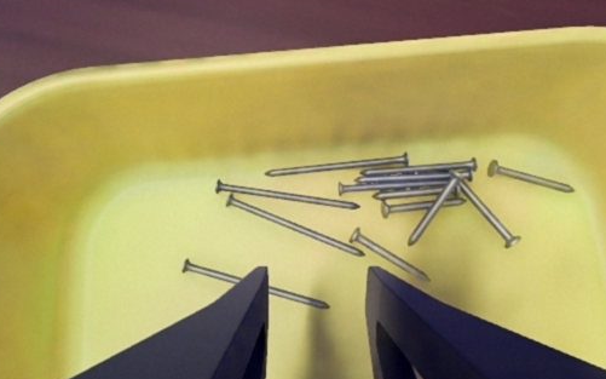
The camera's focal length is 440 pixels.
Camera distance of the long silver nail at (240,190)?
I'd estimate 7.3in.
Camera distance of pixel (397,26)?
I'd estimate 8.3in.
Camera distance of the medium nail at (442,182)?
I'd estimate 7.3in.
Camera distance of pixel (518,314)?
I'd estimate 7.0in.
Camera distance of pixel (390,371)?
I'd estimate 3.8in.
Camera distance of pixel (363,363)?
I'd estimate 6.8in.
